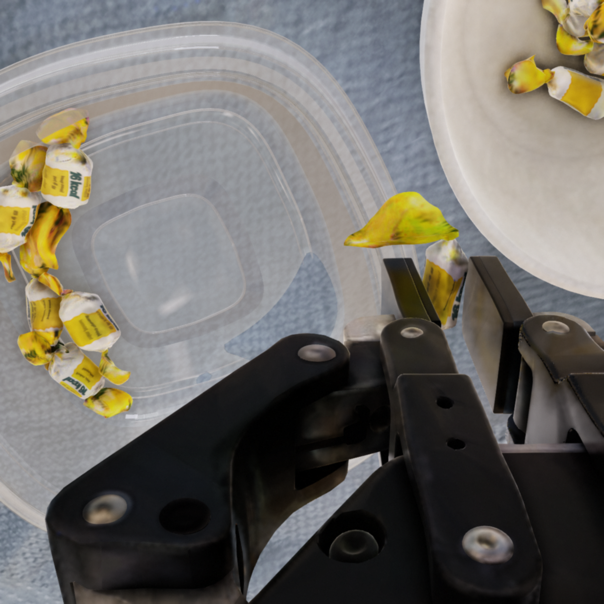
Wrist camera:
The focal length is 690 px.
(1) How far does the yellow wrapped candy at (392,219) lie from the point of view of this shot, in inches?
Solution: 6.2 inches
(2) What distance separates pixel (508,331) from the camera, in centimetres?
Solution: 13.6 centimetres
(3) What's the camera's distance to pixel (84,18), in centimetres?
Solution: 23.9 centimetres
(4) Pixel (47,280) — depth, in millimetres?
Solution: 265 millimetres
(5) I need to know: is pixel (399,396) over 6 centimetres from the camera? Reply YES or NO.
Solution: YES
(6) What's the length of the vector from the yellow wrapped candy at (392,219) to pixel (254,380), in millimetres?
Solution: 62 millimetres
